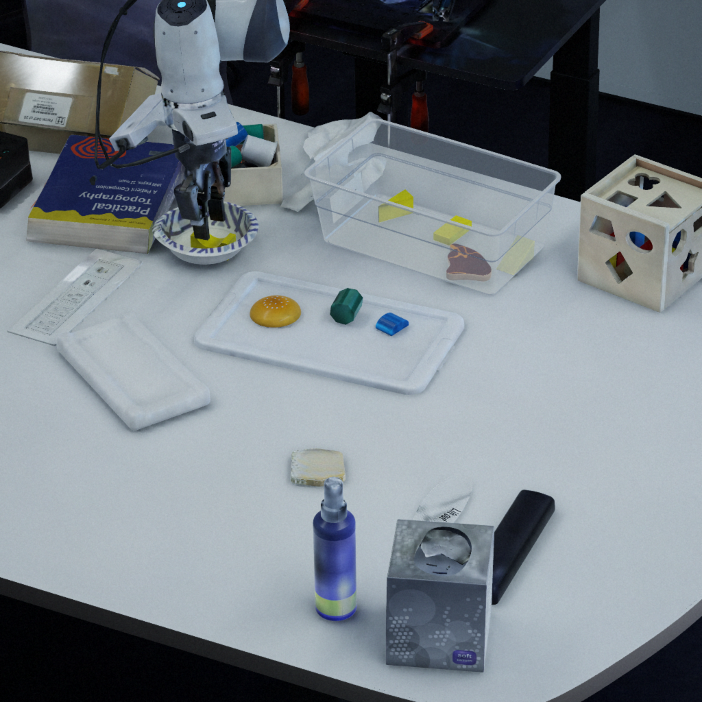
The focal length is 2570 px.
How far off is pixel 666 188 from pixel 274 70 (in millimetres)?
715

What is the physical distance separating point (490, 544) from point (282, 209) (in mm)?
1004

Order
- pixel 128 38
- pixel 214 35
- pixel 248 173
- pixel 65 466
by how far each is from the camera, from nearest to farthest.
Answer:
pixel 65 466, pixel 214 35, pixel 248 173, pixel 128 38

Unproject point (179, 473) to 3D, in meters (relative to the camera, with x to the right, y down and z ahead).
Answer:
(-0.221, 0.157, 3.299)

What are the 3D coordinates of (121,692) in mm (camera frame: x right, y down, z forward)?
(-363, 541, 4066)

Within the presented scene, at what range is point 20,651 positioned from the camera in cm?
415.0

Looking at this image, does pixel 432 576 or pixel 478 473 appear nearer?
pixel 432 576

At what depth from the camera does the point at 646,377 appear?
3.461 meters

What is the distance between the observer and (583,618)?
3054mm

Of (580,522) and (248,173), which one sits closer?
(580,522)

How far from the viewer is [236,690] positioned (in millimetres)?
4067

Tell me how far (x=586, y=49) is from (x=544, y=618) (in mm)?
1970

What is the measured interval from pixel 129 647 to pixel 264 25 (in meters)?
1.128

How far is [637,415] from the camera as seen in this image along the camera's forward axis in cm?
338.9

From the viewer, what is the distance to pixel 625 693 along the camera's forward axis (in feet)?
13.288

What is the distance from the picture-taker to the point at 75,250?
147.35 inches

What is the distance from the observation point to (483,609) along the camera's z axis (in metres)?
2.923
